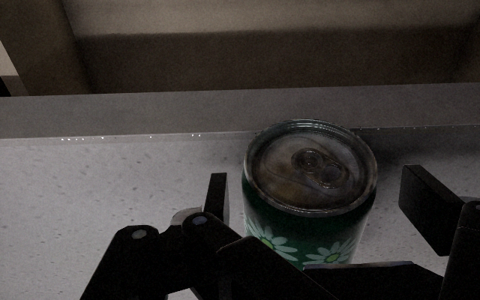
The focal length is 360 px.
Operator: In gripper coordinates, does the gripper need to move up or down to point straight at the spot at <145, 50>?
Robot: up
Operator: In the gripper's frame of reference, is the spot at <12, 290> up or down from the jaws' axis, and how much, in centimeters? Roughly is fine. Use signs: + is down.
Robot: 13
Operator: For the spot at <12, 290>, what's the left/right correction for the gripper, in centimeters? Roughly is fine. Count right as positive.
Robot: -22
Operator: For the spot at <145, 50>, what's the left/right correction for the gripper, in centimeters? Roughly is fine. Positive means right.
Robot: -12
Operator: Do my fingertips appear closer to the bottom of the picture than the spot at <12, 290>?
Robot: no
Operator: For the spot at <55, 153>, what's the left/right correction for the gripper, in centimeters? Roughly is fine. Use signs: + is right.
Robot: -13
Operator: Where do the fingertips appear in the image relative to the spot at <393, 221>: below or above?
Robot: above
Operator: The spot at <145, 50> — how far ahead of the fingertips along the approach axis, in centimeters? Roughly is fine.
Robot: 18
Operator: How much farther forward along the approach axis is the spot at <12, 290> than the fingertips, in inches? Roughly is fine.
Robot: 3
